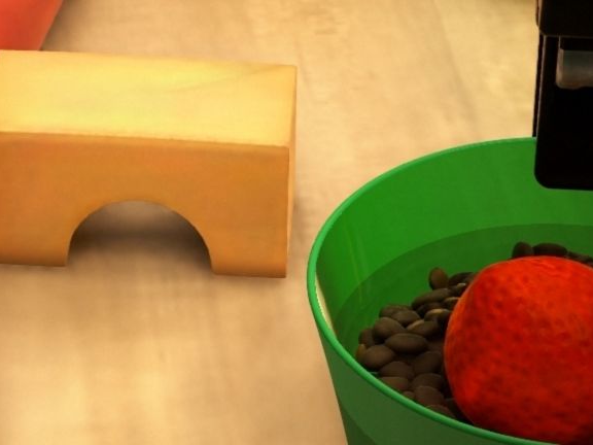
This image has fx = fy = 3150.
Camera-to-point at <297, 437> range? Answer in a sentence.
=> From the viewpoint of this photo, the point at <297, 437> is 72.1 cm away.
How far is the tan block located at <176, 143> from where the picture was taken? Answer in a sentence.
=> Measured from the camera, the tan block located at <176, 143> is 75.2 cm away.
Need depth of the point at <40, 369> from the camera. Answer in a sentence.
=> Along the camera's viewing axis, the point at <40, 369> is 74.0 cm out.
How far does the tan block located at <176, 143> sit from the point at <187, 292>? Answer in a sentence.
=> The vector from the point at <187, 292> to the tan block located at <176, 143> has a length of 3.9 cm.
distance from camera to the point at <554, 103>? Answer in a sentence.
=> Looking through the camera, the point at <554, 103> is about 72.5 cm away.
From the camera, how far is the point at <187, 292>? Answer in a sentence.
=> In this image, the depth of the point at <187, 292> is roughly 76.7 cm.
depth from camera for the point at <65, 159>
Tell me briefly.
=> The point at <65, 159> sits 75.6 cm from the camera.
